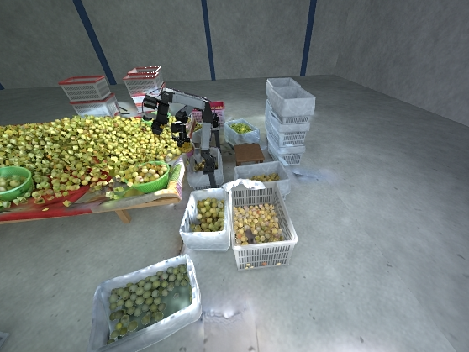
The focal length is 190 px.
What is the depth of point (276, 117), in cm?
187.3
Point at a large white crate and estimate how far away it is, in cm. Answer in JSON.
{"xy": [271, 189], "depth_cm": 142.3}
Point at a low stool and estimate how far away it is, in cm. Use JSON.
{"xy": [245, 154], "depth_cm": 174.8}
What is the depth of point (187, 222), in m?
1.23
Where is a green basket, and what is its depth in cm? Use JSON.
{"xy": [2, 172], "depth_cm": 119.5}
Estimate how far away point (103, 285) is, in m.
0.90
